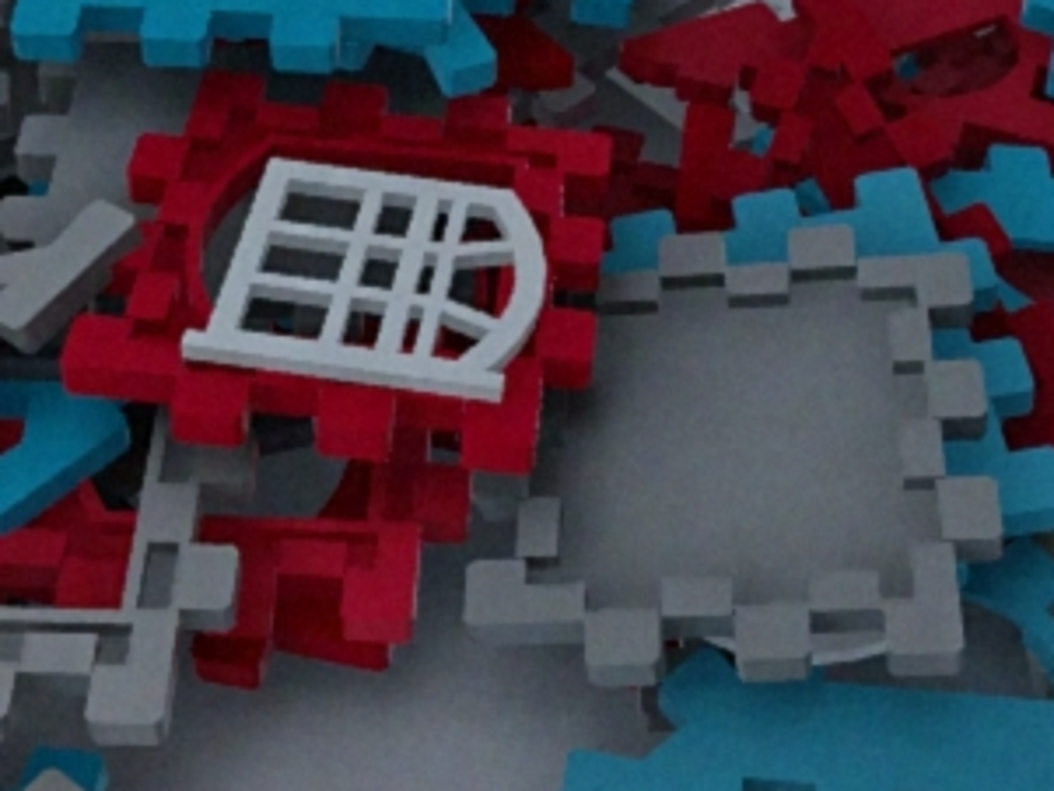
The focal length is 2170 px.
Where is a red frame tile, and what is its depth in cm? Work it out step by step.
Position in the image: (541, 166)
Edges: (133, 249), (559, 290)
Apparent span = sqrt((559 - 133)**2 + (290 - 249)**2) = 428 px
Actual span ~ 4.5 cm
Depth = focal length * actual span / apparent span = 2170 * 4.5 / 428 = 22.8 cm
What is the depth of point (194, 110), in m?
0.247
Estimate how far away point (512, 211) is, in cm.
23.4
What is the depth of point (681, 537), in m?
0.219
